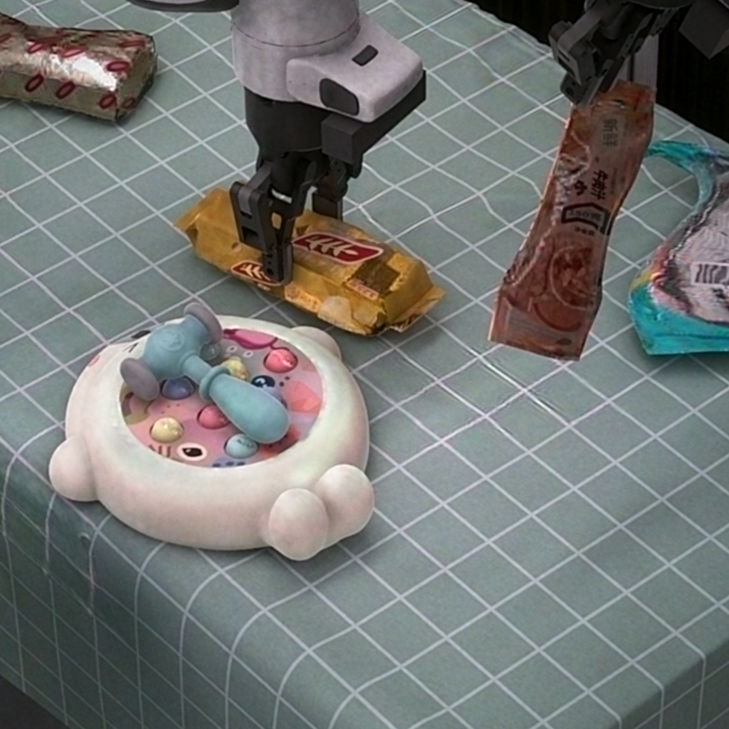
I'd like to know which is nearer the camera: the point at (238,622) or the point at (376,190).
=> point at (238,622)
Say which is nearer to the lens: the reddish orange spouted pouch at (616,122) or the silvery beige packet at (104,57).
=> reddish orange spouted pouch
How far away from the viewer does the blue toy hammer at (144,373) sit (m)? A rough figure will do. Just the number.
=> 2.0
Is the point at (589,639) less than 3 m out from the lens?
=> Yes.
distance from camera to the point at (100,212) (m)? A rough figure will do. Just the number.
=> 2.3
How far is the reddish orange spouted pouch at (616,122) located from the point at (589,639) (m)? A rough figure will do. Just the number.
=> 0.3
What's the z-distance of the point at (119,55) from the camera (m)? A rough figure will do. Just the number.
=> 2.4
